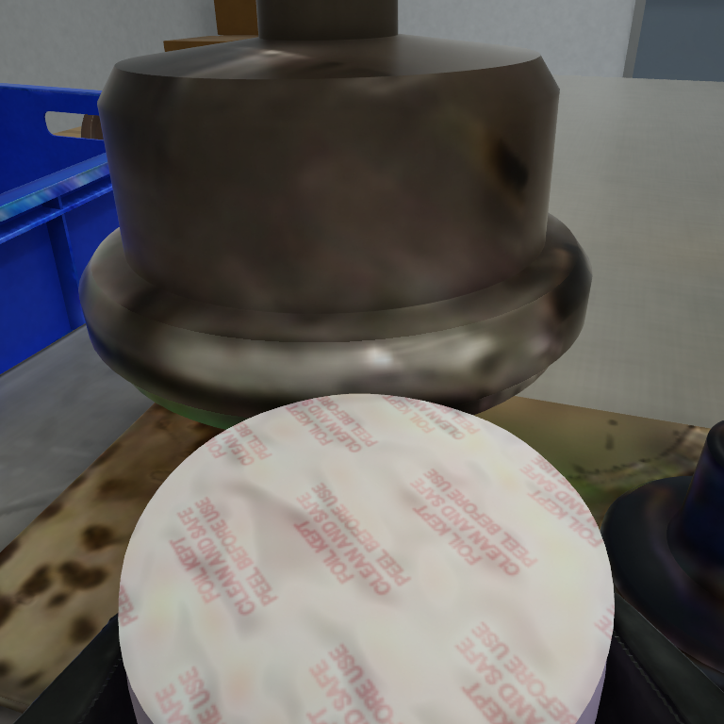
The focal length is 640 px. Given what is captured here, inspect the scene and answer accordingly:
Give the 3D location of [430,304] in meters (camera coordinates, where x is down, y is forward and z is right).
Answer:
(-0.011, 0.127, 0.013)

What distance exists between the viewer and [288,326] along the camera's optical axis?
121 mm

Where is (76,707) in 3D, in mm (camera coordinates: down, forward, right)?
(40, 74, -33)

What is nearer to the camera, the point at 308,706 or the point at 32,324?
the point at 308,706

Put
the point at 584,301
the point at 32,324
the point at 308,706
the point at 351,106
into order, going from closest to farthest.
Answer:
the point at 308,706 < the point at 351,106 < the point at 584,301 < the point at 32,324

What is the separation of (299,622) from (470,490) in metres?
0.030

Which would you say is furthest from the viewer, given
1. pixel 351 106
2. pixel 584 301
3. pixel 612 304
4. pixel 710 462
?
pixel 612 304

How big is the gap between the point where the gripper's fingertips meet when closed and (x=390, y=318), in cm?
5.5

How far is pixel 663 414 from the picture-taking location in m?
0.283

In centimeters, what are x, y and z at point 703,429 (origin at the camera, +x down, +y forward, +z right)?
(2.7, 25.7, 13.7)

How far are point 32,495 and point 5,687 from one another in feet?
0.280

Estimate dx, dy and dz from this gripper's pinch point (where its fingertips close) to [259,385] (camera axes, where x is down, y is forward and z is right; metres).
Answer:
(-0.036, 0.021, -0.020)

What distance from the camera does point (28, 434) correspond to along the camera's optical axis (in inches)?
10.70

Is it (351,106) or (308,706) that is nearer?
(308,706)

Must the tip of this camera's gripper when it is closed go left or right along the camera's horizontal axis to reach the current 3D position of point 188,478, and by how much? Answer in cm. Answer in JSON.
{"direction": "left", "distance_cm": 2.6}

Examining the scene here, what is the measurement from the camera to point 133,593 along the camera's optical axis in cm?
7.7

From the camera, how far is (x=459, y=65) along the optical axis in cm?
11.8

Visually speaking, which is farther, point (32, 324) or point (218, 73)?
point (32, 324)

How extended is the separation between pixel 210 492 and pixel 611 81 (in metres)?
1.443

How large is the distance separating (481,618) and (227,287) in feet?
0.258

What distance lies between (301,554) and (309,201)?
62mm

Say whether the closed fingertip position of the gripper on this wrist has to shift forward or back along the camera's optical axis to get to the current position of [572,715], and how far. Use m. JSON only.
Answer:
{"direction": "back", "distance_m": 0.034}

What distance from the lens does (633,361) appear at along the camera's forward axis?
12.77 inches

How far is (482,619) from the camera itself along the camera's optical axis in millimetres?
73

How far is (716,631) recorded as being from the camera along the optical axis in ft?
0.536

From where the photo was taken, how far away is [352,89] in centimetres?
10.9
